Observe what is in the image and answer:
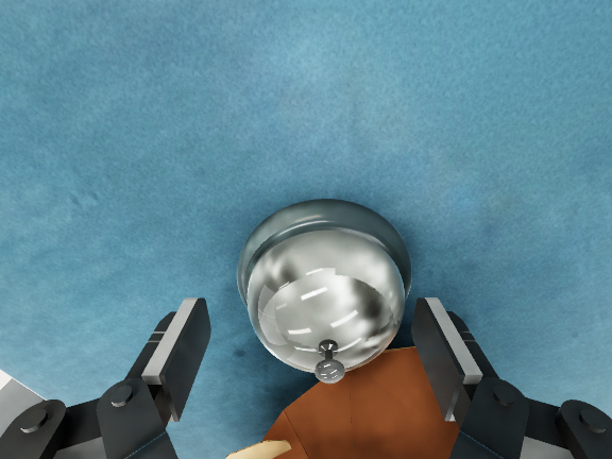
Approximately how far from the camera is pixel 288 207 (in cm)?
12.5

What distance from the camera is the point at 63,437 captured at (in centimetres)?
7.6

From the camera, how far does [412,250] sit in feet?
0.45

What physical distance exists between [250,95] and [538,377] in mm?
216

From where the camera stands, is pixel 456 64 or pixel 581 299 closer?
pixel 456 64

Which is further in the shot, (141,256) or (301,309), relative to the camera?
(141,256)

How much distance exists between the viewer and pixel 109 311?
15.6 cm

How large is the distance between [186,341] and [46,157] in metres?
0.09

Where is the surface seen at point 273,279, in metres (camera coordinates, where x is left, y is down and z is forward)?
(0.012, 0.018, 0.109)

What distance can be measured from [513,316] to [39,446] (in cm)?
18.7

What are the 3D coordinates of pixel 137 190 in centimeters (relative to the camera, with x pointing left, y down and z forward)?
(7.0, -1.6, 12.6)

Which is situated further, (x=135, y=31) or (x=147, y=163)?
(x=147, y=163)

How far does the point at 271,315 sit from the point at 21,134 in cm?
11.7

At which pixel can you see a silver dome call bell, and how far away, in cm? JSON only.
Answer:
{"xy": [296, 277], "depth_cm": 10.5}

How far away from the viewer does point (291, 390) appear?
0.600 ft

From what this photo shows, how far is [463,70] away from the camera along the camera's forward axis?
10.4cm

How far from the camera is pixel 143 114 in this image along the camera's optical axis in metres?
0.11

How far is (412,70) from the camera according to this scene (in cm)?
10.4
